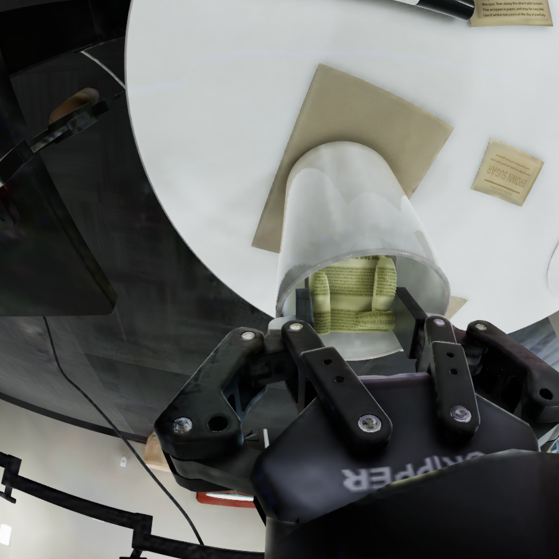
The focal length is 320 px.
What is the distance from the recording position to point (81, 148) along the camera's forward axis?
2.945 feet

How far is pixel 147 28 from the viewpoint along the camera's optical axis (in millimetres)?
150

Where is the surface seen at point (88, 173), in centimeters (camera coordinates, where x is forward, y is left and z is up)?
(97.2, 69.1, 39.2)

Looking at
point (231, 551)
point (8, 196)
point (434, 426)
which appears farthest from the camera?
point (231, 551)

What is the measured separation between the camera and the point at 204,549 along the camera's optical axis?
27.0cm

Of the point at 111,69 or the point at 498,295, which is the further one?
the point at 111,69

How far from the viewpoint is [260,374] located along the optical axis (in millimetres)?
120

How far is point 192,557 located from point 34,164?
0.432 metres

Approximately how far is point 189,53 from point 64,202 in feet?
3.973

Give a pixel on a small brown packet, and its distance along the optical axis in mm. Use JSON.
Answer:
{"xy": [516, 168], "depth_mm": 205}

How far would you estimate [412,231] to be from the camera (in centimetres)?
13.5

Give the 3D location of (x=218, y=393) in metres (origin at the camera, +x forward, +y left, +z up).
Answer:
(0.087, 0.018, -0.033)

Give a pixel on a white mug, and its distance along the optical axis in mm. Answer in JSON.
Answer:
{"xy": [350, 192], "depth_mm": 154}

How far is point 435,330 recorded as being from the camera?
114 mm

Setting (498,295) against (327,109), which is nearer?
(327,109)

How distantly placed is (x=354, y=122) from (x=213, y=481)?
0.713ft

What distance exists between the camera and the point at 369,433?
0.219ft

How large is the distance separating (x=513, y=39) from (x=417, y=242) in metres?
0.181

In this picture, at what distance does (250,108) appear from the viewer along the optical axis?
0.645 ft
